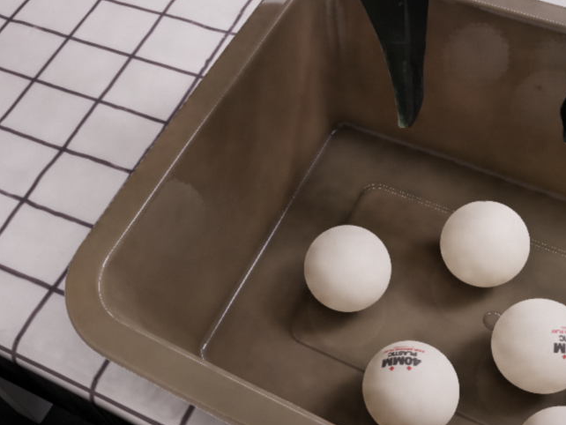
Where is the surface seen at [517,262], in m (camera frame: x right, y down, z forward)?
(0.104, 0.022, 0.342)

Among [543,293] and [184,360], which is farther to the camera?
[543,293]

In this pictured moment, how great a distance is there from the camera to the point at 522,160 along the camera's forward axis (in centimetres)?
39.2

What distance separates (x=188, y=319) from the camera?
0.35 meters

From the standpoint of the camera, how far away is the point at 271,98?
366mm

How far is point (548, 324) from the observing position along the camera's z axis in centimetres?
31.2

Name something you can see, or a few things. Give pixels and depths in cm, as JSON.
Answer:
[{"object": "white table tennis ball", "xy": [344, 257], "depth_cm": 33.6}]

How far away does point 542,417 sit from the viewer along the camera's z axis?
0.986 feet

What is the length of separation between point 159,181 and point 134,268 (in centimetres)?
3.7

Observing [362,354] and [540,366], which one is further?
[362,354]

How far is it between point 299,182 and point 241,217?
5.5 cm

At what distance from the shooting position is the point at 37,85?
46.8cm

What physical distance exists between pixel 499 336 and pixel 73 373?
196 millimetres

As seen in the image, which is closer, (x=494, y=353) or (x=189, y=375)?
(x=189, y=375)

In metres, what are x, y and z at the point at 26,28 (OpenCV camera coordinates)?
(-0.167, -0.120, 0.496)

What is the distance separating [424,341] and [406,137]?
0.12 metres

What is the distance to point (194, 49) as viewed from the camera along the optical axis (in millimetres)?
476

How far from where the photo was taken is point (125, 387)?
35.4cm
